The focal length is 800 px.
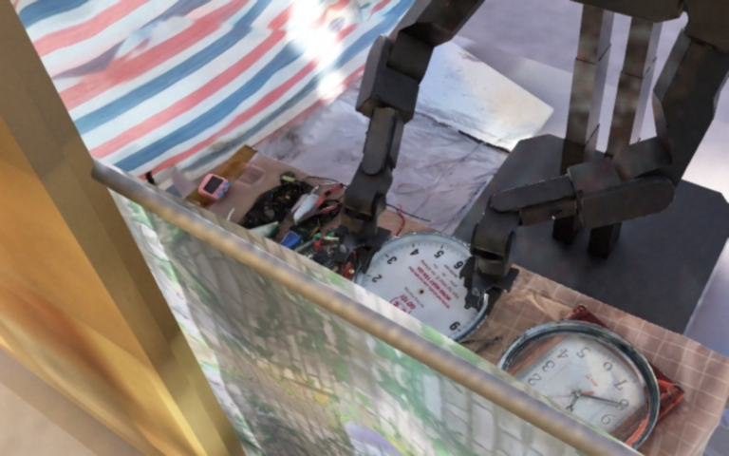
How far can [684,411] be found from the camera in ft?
4.812

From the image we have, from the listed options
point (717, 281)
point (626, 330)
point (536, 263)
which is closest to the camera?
point (626, 330)

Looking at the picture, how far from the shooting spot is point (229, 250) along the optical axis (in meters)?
0.929

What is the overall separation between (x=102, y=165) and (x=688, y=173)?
1.937 m

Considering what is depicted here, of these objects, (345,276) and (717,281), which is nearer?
(345,276)

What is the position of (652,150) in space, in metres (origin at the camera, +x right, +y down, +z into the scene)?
(0.520, -0.140, 1.450)

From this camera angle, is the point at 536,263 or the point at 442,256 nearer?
the point at 442,256

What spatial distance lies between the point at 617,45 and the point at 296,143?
47.10 inches

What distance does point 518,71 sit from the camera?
2.825m

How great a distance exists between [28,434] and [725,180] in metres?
2.107

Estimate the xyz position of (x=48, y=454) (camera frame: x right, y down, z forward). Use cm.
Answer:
(-81.4, 58.4, 207.3)

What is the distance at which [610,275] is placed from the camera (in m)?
1.956

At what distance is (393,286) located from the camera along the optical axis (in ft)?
5.468

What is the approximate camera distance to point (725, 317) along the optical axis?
6.952 feet

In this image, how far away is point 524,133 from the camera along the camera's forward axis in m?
2.611

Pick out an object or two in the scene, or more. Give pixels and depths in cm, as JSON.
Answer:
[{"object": "pink digital timer", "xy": [214, 183], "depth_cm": 192.9}]

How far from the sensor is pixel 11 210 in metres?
1.122

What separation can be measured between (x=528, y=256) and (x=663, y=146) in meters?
0.624
